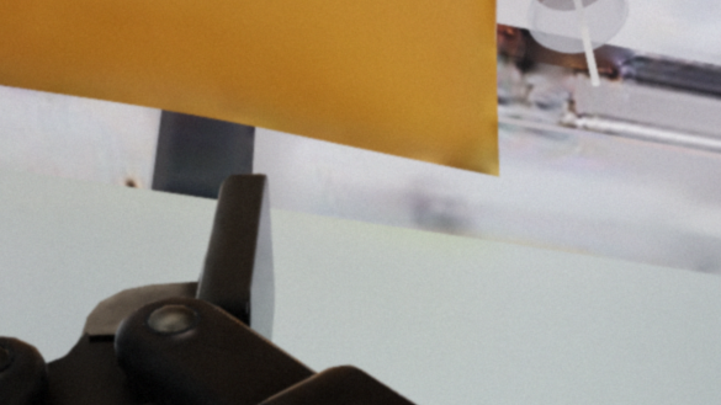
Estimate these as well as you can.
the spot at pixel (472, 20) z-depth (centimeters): 72
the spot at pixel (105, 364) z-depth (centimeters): 12
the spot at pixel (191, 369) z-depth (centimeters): 10
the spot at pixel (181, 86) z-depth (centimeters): 70
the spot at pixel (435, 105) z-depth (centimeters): 72
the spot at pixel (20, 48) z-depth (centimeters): 68
